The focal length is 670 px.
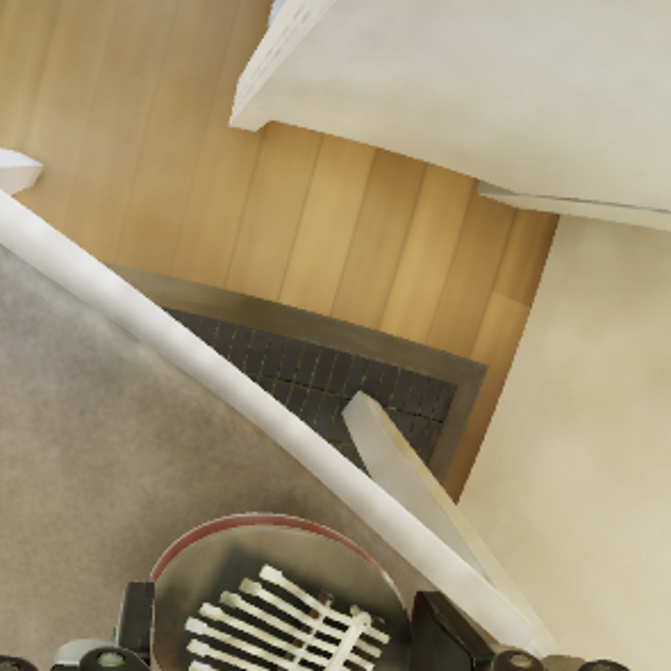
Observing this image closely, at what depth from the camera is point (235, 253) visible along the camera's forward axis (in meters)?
0.655

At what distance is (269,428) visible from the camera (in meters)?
0.212

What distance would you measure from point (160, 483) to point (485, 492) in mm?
603

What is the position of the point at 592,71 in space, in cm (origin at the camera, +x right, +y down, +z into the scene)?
(9.1, -9.4, 21.2)

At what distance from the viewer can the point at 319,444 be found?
0.220 m

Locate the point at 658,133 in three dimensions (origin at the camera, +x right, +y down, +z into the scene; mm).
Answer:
(135, -89, 253)

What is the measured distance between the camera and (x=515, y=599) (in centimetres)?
32.6

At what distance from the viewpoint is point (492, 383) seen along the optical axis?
2.464 feet

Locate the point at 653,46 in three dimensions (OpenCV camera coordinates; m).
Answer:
(0.094, -0.086, 0.170)

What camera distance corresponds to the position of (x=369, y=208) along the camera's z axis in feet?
2.220

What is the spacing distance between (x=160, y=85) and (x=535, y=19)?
497 mm

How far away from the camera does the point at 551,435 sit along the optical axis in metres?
0.643

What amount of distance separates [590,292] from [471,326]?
14.2cm

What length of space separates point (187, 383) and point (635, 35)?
164mm

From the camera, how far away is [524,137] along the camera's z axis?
14.20 inches

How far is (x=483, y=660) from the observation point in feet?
0.417

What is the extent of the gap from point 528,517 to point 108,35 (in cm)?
61.9
